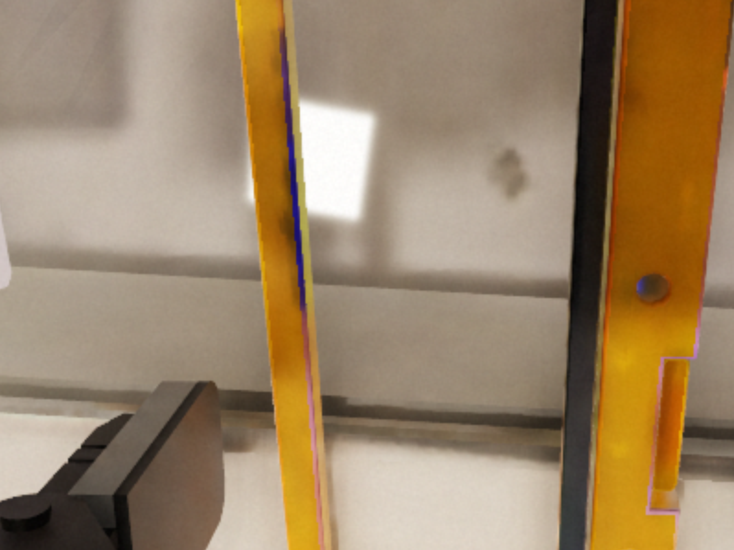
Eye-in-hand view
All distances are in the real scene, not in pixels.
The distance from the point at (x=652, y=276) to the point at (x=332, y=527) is 6.6 centimetres.
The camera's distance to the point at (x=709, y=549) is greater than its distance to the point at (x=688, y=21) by 3.9 centimetres.
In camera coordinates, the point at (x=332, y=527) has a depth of 16.7 centimetres.
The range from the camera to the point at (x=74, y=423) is 16.5 centimetres.
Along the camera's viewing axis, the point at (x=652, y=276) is 13.7 centimetres out.
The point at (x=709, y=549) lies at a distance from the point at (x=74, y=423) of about 10.1 centimetres.
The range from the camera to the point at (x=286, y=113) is 13.2 centimetres.
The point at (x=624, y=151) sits 12.9 centimetres from the camera.
